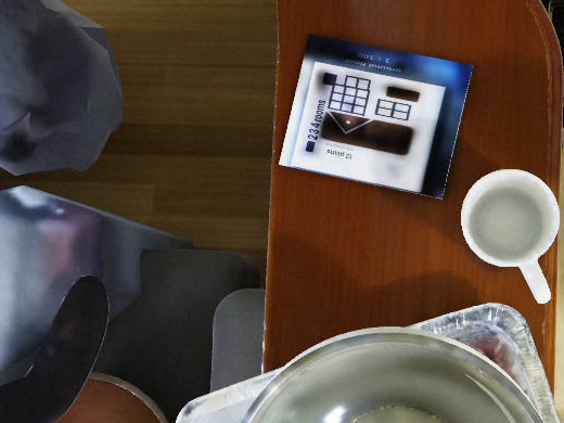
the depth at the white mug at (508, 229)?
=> 113.3 cm
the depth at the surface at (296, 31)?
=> 118.6 cm
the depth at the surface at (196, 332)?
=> 180.6 cm
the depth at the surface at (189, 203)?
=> 229.5 cm
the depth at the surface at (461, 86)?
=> 115.5 cm
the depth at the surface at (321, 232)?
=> 116.5 cm
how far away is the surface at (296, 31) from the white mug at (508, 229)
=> 27.8 cm
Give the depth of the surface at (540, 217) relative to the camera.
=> 112.2 cm
